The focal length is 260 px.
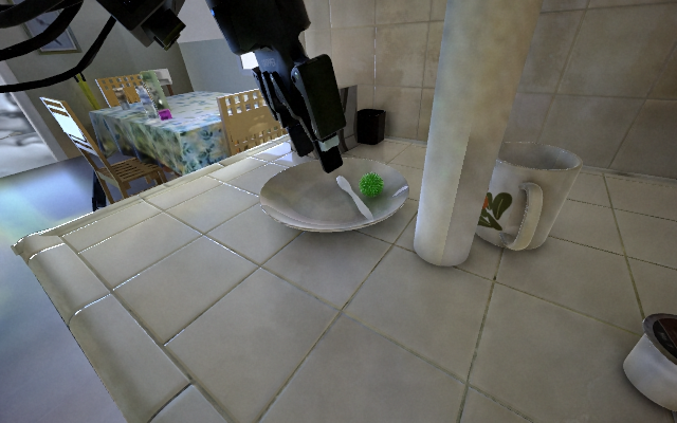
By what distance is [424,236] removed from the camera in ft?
0.920

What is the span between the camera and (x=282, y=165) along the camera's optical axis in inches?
21.29

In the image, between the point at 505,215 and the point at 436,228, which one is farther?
the point at 505,215

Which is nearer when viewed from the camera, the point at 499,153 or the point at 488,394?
the point at 488,394

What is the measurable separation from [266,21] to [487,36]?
0.508 feet

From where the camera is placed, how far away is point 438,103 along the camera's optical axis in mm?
216

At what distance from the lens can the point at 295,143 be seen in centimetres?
31.7

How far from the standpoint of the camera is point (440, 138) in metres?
0.223

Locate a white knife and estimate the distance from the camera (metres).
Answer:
(342,183), 0.428 metres

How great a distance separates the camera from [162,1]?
0.139 m

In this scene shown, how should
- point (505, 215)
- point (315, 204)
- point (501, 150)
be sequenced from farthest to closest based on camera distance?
point (315, 204)
point (501, 150)
point (505, 215)

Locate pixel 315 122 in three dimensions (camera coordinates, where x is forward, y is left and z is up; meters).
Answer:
(0.215, 0.019, 0.073)

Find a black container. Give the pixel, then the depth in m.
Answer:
[372, 129], 0.587 m

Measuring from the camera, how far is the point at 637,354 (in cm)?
18.0

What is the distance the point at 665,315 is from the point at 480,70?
0.209 m

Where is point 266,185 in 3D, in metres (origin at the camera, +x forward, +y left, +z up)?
(0.403, 0.111, 0.040)

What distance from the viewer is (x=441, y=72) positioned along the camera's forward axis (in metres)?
0.206

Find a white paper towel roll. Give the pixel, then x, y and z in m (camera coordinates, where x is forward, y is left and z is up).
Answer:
[478,49], at (0.178, -0.094, 0.109)

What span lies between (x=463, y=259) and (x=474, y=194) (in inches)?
3.33

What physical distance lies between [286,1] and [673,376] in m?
0.354
